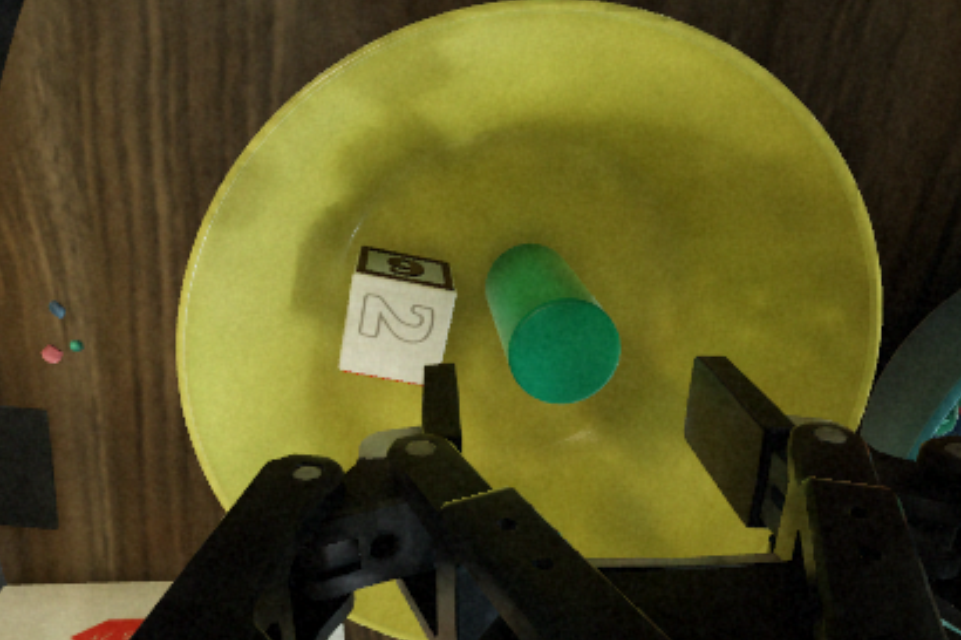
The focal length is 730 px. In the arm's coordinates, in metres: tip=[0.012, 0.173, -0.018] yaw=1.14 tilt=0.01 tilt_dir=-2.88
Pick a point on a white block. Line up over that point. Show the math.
White block: at (418, 305)
Where the gripper would land: (556, 372)
Gap right in the image ~ -0.035 m
Gap up in the image ~ 0.009 m
Image right, in the arm's axes = (cos(yaw), sin(yaw)) = (cos(1.14), sin(1.14)) = (0.418, 0.909)
Image up, in the arm's axes = (-sin(yaw), cos(yaw)) = (-0.909, 0.418)
Move = gap right * image right + gap up * image up = -0.035 * (0.418, 0.909) + 0.009 * (-0.909, 0.418) = (-0.023, -0.028) m
Goal = tip + move = (0.012, 0.173) + (-0.023, -0.028) = (-0.011, 0.145) m
Length of the move = sqrt((-0.023)**2 + (-0.028)**2) = 0.036 m
Already lined up (within 0.02 m)? 0.036 >= 0.02, so no
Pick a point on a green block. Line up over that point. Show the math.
Green block: at (580, 352)
Where the gripper would land: (556, 372)
Gap right in the image ~ 0.005 m
Gap up in the image ~ 0.006 m
Image right, in the arm's axes = (cos(yaw), sin(yaw)) = (cos(1.14), sin(1.14)) = (0.418, 0.909)
Image up, in the arm's axes = (-sin(yaw), cos(yaw)) = (-0.909, 0.418)
Move = gap right * image right + gap up * image up = 0.005 * (0.418, 0.909) + 0.006 * (-0.909, 0.418) = (-0.003, 0.007) m
Goal = tip + move = (0.012, 0.173) + (-0.003, 0.007) = (0.009, 0.180) m
Length of the move = sqrt((-0.003)**2 + 0.007**2) = 0.008 m
Already lined up (within 0.02 m)? 0.008 < 0.02, so yes
